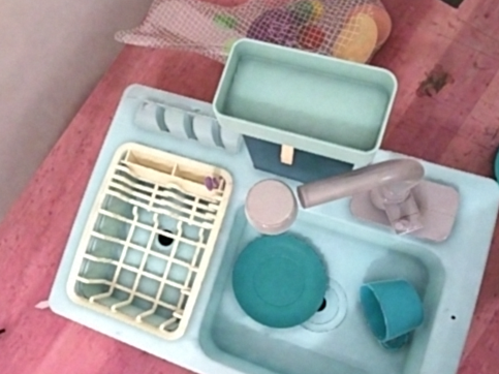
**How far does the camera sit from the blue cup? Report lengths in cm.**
52.4 cm.

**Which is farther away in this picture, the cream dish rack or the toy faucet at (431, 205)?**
The cream dish rack.

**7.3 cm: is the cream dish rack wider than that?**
Yes.

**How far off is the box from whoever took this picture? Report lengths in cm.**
38.6 cm.

